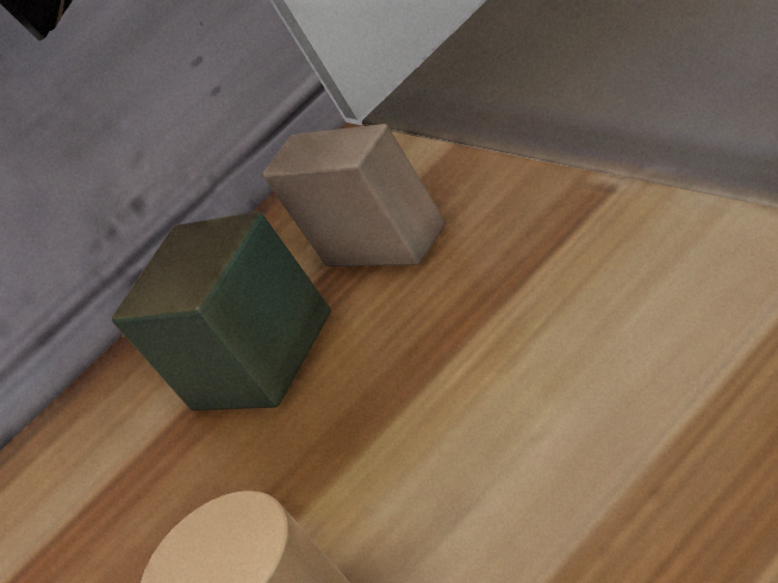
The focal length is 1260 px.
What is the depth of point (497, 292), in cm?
26.4
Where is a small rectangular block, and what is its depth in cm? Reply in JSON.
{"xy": [329, 190], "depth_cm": 27.5}
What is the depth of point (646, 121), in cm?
28.0
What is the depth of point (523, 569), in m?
0.21
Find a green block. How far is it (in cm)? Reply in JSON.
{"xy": [205, 300], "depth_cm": 25.5}
